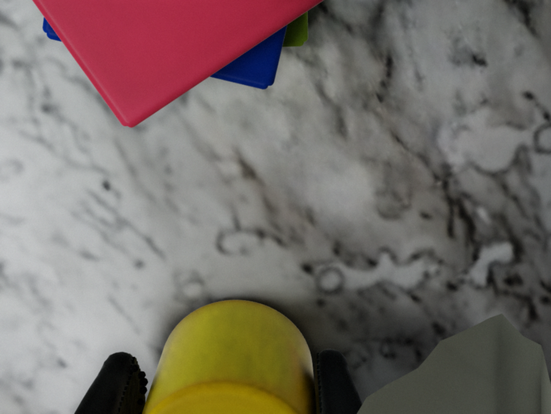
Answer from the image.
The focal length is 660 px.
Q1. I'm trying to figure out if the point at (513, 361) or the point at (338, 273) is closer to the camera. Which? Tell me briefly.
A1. It looks like the point at (513, 361) is nearer.

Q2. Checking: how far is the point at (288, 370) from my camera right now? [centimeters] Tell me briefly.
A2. Approximately 10.9 cm.

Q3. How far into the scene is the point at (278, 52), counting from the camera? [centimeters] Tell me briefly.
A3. Estimated at 8.4 cm.

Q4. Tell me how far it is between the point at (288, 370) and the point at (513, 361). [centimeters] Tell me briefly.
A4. ~9.4 cm

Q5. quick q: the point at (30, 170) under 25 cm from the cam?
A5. yes

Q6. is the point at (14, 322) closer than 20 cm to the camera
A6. yes

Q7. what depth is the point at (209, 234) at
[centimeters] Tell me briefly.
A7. That's 12.4 cm.

